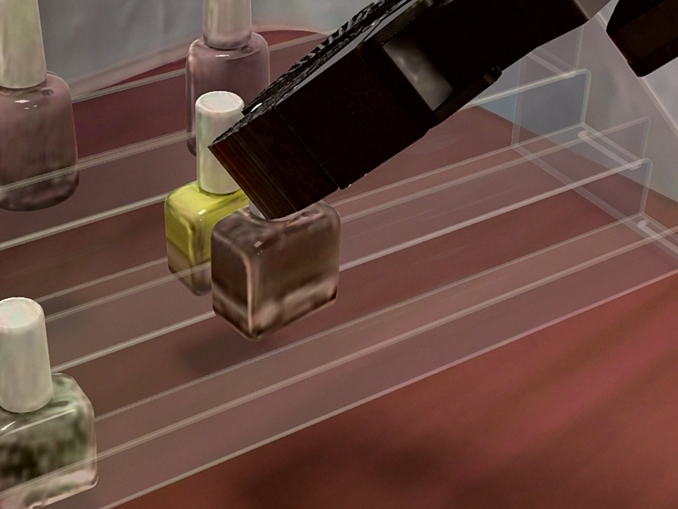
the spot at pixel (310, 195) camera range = 347 mm
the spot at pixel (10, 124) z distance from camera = 453 mm
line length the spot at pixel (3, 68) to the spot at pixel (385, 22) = 176 mm
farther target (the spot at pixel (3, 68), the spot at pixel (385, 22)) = the spot at pixel (3, 68)
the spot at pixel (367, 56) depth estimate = 321 mm
